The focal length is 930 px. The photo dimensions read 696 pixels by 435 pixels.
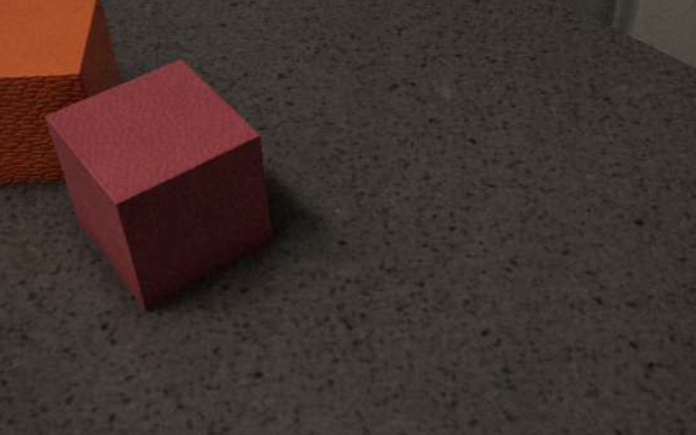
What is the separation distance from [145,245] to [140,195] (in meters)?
0.025

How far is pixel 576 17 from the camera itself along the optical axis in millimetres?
510

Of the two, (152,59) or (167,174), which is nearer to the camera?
(167,174)

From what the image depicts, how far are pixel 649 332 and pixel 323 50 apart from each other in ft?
0.749

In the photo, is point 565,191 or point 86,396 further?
point 565,191

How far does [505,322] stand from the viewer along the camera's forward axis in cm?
36.5

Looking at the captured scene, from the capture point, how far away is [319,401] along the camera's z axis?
1.121ft

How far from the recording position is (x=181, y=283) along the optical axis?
0.375 meters

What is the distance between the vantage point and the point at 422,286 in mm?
379

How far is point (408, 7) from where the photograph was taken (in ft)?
1.703

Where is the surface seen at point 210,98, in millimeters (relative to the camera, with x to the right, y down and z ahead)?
(-54, -47, 367)

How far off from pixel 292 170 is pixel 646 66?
195 mm

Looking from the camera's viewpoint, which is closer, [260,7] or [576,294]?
[576,294]

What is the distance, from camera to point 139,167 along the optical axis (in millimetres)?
340

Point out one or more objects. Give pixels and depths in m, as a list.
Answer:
- pink block [186, 176]: 0.341 m

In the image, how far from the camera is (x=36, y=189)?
422 millimetres

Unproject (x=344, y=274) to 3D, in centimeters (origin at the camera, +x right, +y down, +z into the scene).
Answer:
(-0.1, 2.4, 38.4)

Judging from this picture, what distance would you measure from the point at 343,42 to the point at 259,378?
215mm
